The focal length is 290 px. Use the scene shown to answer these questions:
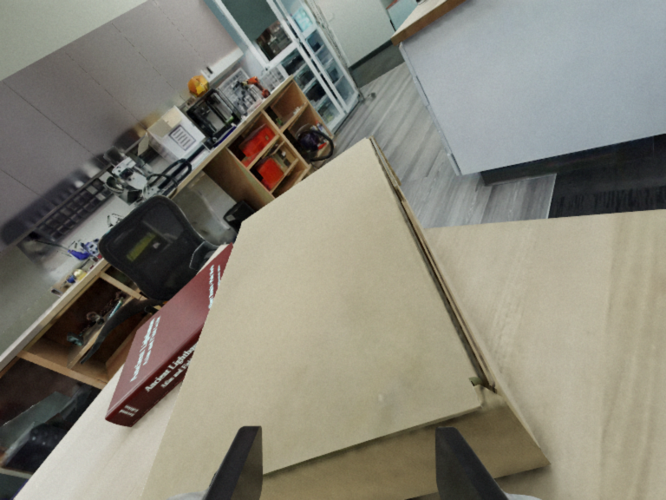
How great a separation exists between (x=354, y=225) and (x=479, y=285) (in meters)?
0.108

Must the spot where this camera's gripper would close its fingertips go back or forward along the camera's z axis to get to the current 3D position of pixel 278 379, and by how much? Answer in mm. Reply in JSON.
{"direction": "forward", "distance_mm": 64}

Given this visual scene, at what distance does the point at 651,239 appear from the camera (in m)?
0.179

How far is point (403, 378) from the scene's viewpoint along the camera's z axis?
125mm

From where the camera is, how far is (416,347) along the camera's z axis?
0.131 metres

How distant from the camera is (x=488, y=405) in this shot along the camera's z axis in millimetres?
105

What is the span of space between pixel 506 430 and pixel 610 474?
0.063m

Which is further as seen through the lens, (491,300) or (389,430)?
(491,300)

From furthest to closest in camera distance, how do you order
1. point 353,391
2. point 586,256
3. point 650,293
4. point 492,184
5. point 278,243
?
1. point 492,184
2. point 278,243
3. point 586,256
4. point 650,293
5. point 353,391

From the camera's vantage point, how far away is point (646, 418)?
134 millimetres

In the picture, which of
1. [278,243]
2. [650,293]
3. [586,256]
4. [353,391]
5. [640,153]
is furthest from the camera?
[640,153]

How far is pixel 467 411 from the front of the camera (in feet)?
0.343

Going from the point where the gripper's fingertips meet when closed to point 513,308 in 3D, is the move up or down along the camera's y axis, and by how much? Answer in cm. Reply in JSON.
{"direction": "up", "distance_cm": 3.0}

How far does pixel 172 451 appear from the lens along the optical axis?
183 millimetres

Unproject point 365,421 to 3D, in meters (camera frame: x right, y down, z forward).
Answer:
(0.014, 0.072, 0.123)

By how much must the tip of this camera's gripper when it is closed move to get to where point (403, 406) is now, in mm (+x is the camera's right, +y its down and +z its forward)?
(23, -7, 13)

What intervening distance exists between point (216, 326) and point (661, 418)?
279 mm

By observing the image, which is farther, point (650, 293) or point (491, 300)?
point (491, 300)

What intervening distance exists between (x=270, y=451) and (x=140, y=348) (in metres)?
0.446

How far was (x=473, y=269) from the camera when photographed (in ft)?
0.793

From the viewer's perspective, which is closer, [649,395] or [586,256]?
[649,395]

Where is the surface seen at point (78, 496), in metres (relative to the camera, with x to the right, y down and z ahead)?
(-0.324, 0.313, 0.374)

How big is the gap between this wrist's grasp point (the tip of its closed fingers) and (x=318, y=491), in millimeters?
74

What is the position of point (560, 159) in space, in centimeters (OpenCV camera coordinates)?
(101.1, -40.2, 130.3)

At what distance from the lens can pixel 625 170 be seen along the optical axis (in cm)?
117.1

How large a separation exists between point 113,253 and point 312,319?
175.6 centimetres

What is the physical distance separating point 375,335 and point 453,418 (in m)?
0.050
